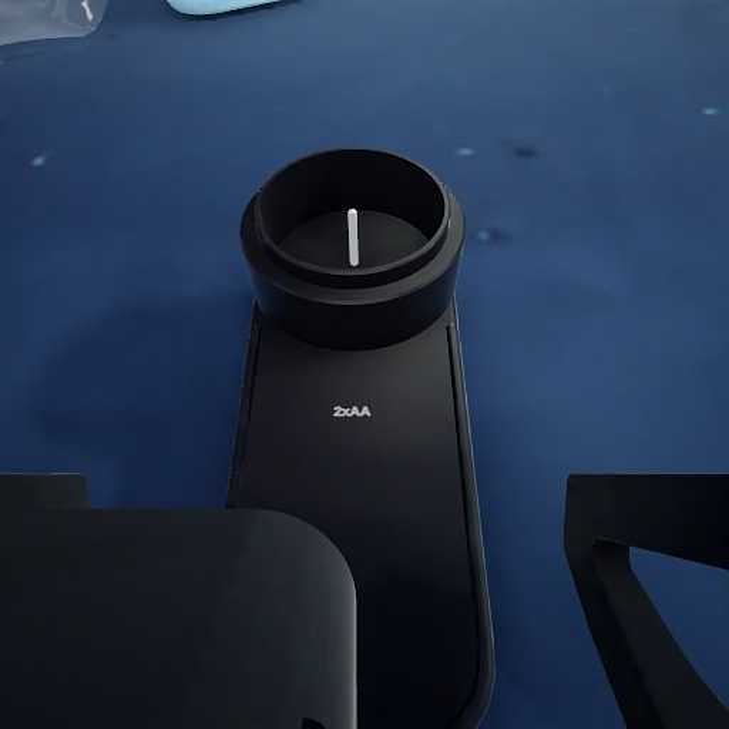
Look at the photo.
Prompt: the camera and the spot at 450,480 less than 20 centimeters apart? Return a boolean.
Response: true

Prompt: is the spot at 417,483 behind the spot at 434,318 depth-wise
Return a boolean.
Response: false

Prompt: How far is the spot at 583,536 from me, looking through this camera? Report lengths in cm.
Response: approx. 10.9 centimeters

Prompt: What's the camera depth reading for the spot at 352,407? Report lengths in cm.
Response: approx. 15.4 centimeters

